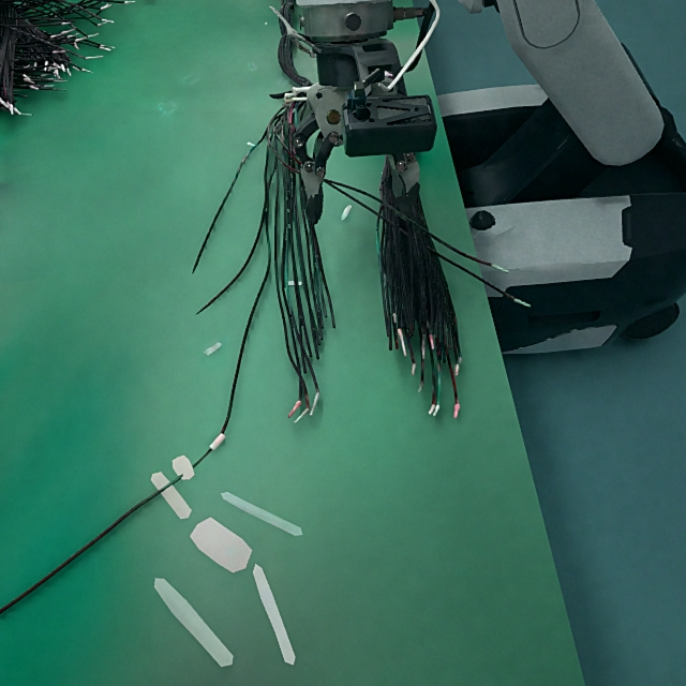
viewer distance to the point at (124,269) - 32 in
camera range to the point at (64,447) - 26 in
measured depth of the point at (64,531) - 24 in
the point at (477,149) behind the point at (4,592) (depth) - 44 in
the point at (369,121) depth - 21 in
